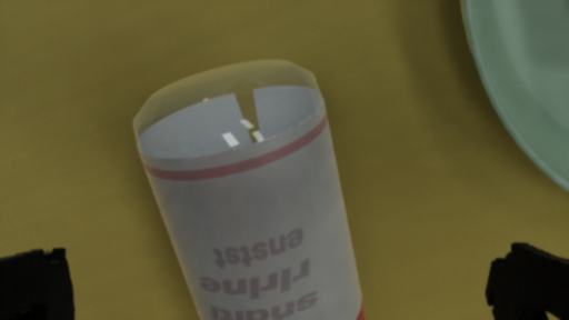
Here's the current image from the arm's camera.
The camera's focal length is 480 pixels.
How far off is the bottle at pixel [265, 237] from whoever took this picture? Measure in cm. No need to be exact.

14 cm

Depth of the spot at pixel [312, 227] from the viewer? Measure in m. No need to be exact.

0.14 m

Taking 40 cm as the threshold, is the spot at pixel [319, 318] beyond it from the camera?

no

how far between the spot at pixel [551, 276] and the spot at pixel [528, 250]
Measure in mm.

8 mm

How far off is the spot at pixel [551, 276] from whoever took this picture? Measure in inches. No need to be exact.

3 in

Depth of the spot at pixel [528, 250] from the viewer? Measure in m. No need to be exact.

0.08 m

